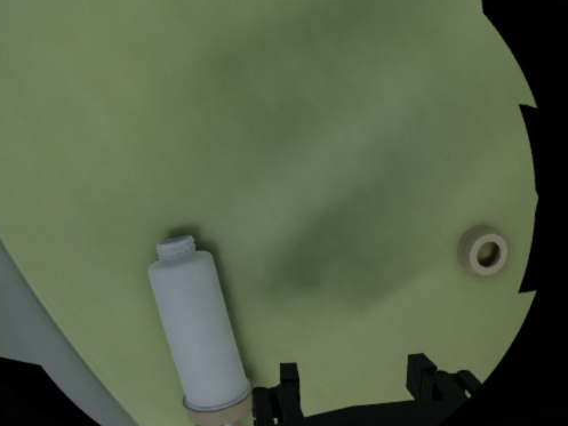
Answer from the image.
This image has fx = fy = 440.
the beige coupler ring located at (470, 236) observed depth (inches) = 11.0
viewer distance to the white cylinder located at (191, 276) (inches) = 9.9
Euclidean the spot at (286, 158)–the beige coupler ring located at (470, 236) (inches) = 5.3
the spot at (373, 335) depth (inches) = 11.8
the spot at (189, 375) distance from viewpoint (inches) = 10.2
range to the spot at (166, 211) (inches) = 11.3
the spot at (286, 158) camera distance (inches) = 11.0
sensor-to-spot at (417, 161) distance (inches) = 11.0
